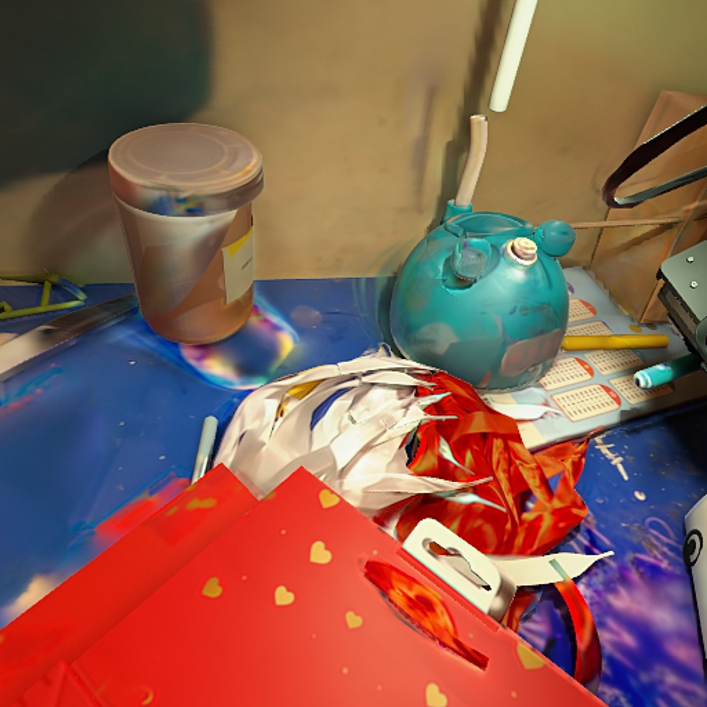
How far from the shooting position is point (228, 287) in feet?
1.258

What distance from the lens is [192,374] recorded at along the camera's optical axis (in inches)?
15.78

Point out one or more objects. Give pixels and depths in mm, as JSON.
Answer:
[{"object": "thick teal marker", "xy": [674, 365], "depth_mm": 360}, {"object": "thin pinkish-brown cable", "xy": [634, 221], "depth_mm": 429}, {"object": "thin pale grey marker", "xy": [202, 470], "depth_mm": 336}, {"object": "yellow marker pen", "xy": [622, 339], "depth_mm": 456}]

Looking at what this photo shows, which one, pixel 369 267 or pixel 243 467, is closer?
pixel 243 467

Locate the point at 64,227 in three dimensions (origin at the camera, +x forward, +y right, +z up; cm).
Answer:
(42.0, -23.3, 10.2)

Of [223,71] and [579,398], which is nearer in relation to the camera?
[223,71]

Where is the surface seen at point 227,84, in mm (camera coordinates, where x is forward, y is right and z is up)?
(373, -90, 192)

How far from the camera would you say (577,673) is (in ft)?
0.883

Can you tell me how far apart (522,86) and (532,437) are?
0.278m

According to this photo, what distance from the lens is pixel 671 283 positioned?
0.310 m

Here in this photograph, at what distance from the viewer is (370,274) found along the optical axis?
51.8 cm

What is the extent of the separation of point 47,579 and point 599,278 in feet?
1.741

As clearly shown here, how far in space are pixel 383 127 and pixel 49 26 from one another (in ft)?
0.771

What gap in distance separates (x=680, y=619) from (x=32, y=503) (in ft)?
1.287

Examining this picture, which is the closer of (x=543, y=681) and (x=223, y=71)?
(x=543, y=681)

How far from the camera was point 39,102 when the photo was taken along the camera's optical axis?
1.169ft

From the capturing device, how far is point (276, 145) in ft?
1.346

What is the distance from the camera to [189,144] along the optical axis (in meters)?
0.354
